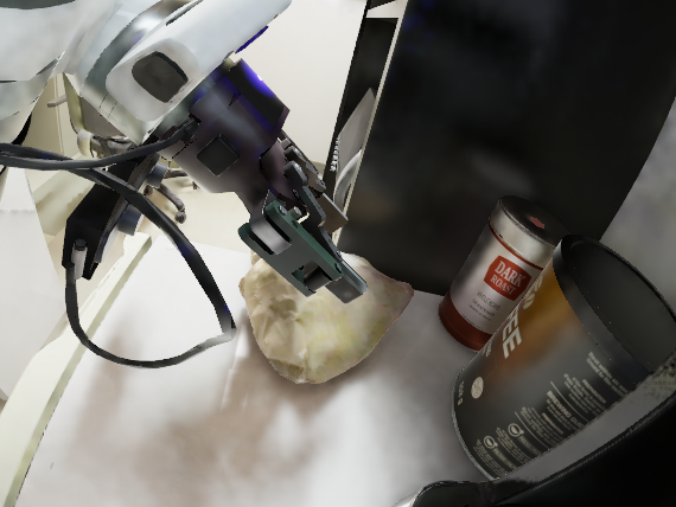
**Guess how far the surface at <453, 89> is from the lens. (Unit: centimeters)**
~27.3 cm.

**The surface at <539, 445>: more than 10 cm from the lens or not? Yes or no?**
Yes.

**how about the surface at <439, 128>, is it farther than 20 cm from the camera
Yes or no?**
Yes.

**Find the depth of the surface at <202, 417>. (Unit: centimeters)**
~22.1 cm.

